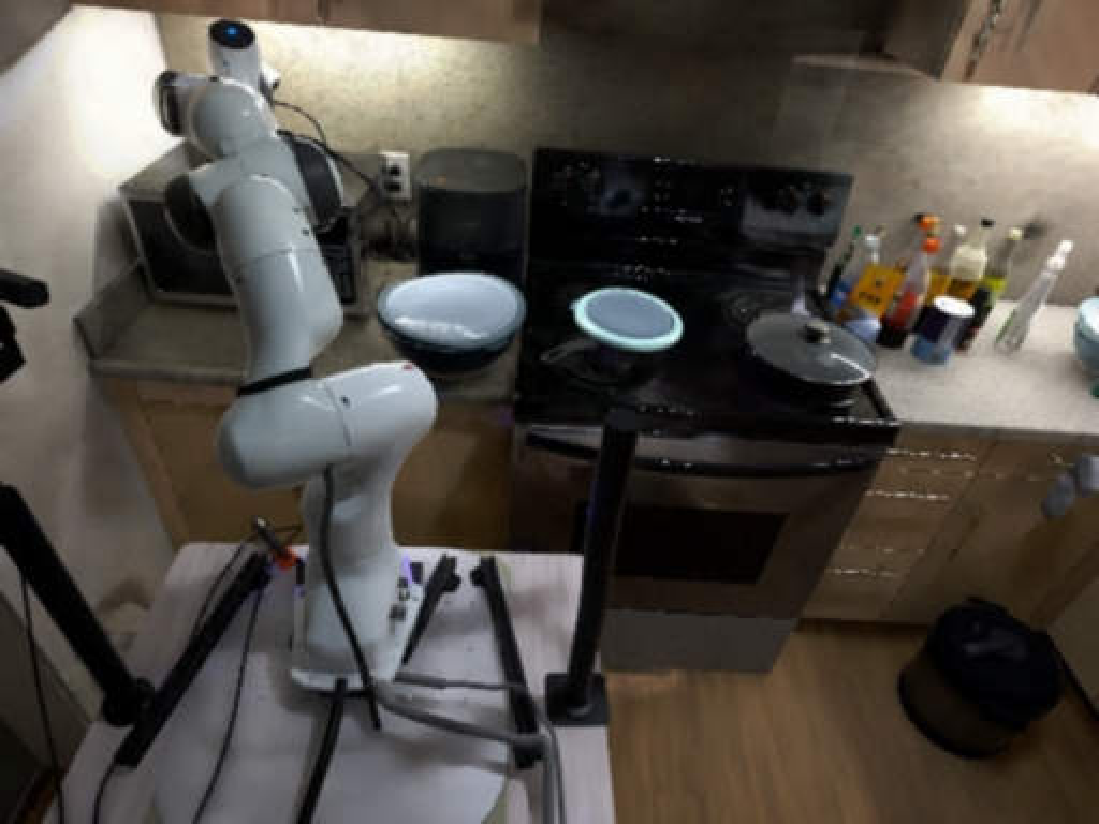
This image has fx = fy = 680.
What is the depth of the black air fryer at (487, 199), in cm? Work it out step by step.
Real span ≈ 24.6 cm
Edge pixels: (416, 199), (527, 199)
Span in the image = 527 − 416 = 111 px
Depth = focal length × real span ÷ span in the image = 680 × 24.6 ÷ 111 = 150.7 cm
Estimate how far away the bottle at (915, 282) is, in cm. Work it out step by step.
Real span ≈ 26.9 cm
Edge pixels: (884, 347), (937, 240)
Span in the image = √((937 − 884)² + (347 − 240)²) = 119 px
Depth = focal length × real span ÷ span in the image = 680 × 26.9 ÷ 119 = 153.7 cm
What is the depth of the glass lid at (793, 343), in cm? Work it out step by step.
Real span ≈ 26.5 cm
Edge pixels: (745, 327), (875, 370)
Span in the image = √((875 − 745)² + (370 − 327)²) = 137 px
Depth = focal length × real span ÷ span in the image = 680 × 26.5 ÷ 137 = 131.5 cm
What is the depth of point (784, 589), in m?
1.641
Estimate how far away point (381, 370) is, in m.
0.807
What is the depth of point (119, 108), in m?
1.414
